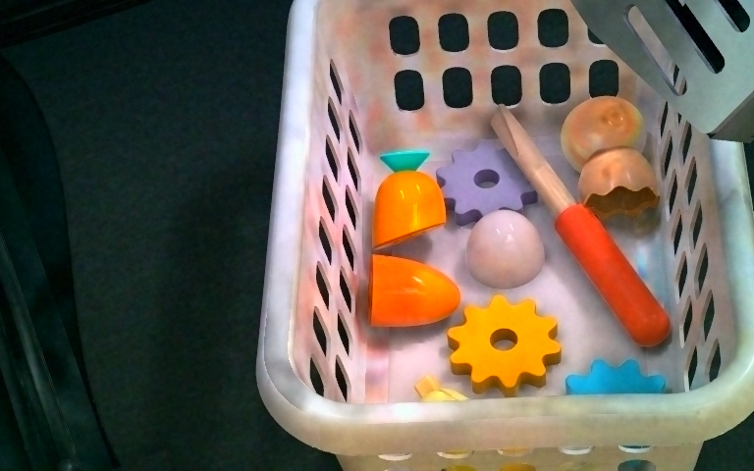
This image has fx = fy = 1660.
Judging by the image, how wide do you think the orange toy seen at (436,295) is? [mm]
30 millimeters
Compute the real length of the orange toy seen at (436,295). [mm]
43 millimeters
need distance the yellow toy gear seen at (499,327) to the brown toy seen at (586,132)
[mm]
109 millimeters
